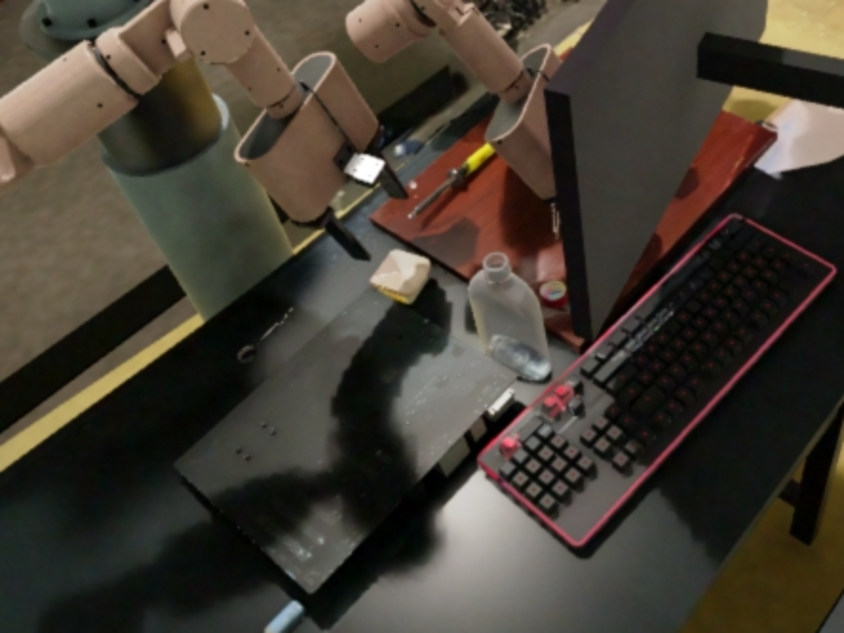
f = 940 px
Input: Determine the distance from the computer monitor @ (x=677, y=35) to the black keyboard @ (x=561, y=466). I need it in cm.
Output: 43.7
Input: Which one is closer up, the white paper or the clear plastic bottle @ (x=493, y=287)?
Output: clear plastic bottle
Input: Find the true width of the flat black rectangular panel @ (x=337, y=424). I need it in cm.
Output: 29.6
